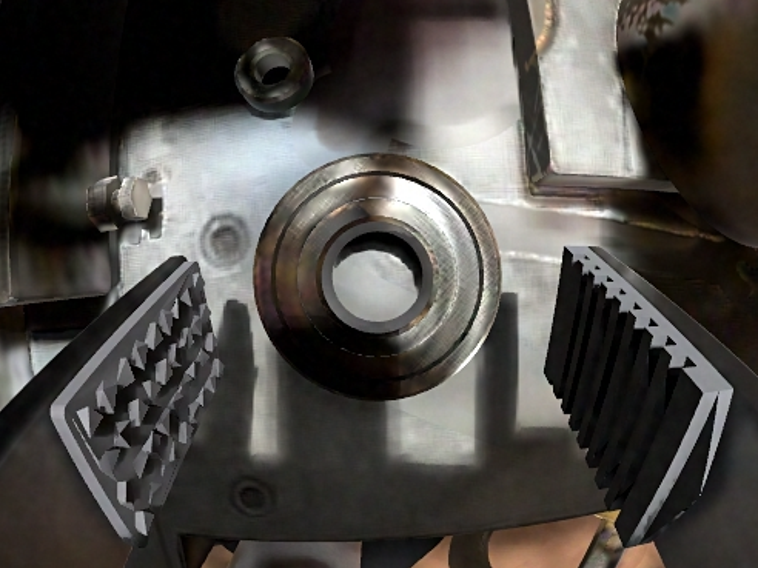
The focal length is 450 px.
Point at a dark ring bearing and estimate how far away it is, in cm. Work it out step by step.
Location: (402, 191)
Edges: (266, 332), (488, 221)
Size in pixels = sqrt((488 - 266)**2 + (332 - 221)**2) = 248 px
Actual size ~ 4.9 cm
Distance from the camera = focal length * actual size / size in pixels = 450 * 4.9 / 248 = 8.9 cm
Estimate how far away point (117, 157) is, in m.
0.102
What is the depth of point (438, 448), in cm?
11.3
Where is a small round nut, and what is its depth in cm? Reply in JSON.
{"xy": [290, 53], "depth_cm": 9.3}
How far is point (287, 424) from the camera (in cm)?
11.1
